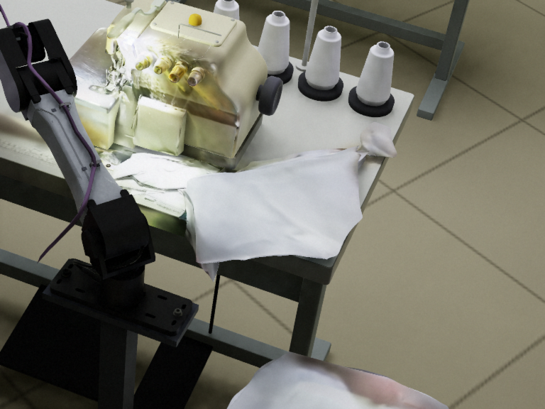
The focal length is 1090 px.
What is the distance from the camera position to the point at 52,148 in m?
1.55

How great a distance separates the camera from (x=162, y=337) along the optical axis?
1523 millimetres

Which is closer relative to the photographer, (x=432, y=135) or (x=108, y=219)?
(x=108, y=219)

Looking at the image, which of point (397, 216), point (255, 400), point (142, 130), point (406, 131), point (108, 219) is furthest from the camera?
point (406, 131)

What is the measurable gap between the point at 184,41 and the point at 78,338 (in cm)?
87.7

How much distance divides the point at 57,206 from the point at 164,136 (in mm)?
542

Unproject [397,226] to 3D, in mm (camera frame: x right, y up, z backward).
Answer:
(336, -58, -2914)

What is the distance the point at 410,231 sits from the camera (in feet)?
9.52

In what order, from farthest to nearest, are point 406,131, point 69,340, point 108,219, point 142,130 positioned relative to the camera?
point 406,131
point 69,340
point 142,130
point 108,219

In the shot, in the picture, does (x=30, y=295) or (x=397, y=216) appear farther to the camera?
(x=397, y=216)

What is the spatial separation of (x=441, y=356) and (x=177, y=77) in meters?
1.18

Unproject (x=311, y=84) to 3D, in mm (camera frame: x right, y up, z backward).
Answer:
(72, 223, -2015)

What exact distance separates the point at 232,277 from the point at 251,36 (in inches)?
59.81

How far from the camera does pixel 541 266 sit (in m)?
2.86

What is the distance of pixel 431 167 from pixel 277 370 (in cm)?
151.7

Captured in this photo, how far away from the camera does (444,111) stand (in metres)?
3.35

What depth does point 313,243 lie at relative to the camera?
167.0 centimetres

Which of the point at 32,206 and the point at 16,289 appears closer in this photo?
the point at 32,206

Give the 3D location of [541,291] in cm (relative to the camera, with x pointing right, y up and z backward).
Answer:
(69.1, -22.3, -278.9)

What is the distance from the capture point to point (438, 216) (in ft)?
9.73

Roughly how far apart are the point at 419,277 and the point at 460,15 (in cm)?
93.0

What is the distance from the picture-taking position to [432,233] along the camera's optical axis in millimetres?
2909

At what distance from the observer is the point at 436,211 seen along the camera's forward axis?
2.98m
